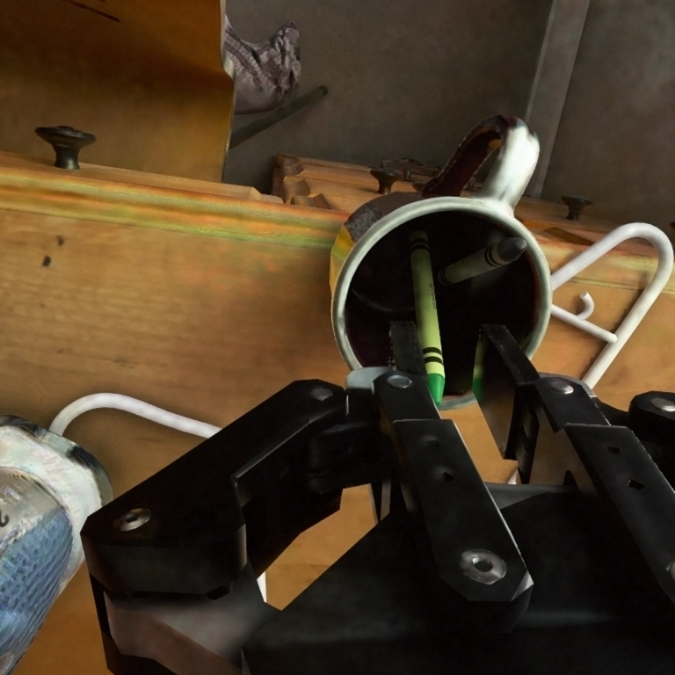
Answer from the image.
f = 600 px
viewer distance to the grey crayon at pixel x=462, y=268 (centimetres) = 23.4
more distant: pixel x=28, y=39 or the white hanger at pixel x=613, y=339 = pixel x=28, y=39
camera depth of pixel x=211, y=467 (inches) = 3.8
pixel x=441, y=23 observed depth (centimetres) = 90.9
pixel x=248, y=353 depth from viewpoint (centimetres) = 28.9
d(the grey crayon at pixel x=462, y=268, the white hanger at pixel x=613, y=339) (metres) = 0.115
